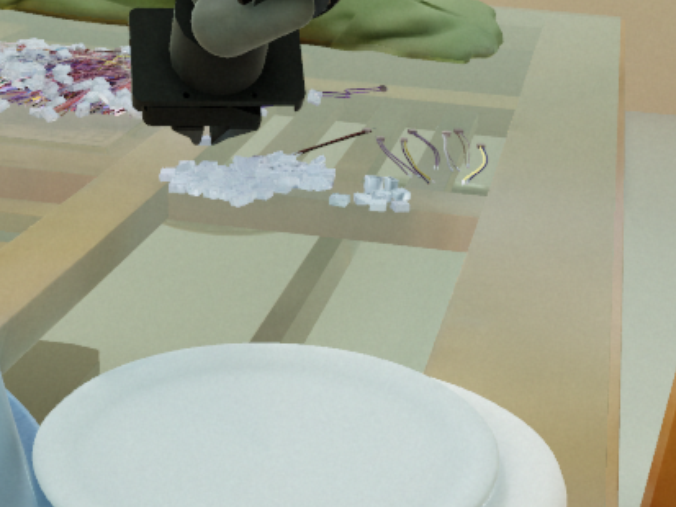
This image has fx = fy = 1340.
**Question:** Give me the range from the camera to the white saucer near (198, 484). Report lengths in cm. No need to be exact. Format: JSON
**Answer:** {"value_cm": 42}

**Question:** The point at (85, 430) is how far from the camera? Report lengths in cm. No need to be exact. Format: JSON
**Answer:** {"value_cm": 45}

**Question:** I'm trying to tell which is farther from the camera, the point at (97, 74) or the point at (115, 489). Format: JSON
**Answer:** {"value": "point at (97, 74)"}

